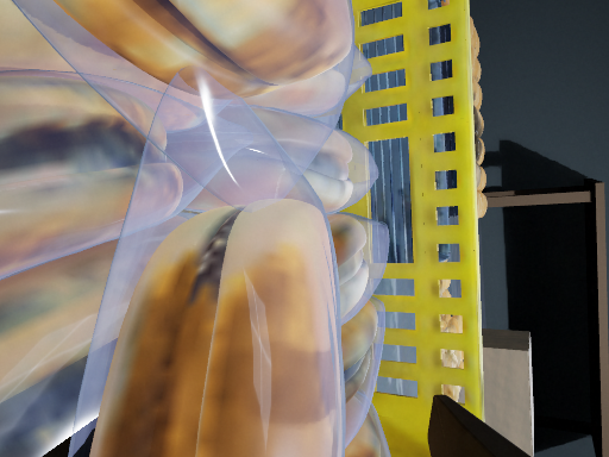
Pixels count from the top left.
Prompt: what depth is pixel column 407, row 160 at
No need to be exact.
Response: 113 centimeters from the camera.

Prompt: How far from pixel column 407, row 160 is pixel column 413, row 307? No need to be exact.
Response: 85 centimeters

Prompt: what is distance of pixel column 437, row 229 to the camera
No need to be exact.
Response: I'd say 32 centimeters.

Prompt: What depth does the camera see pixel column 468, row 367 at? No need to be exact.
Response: 31 centimeters from the camera.

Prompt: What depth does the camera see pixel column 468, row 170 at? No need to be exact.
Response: Maybe 31 centimeters.

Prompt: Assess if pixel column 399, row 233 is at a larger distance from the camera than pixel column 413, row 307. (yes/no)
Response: Yes

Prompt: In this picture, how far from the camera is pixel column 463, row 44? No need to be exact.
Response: 31 centimeters, roughly.

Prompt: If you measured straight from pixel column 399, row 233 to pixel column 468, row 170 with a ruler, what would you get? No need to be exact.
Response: It's about 85 centimeters.

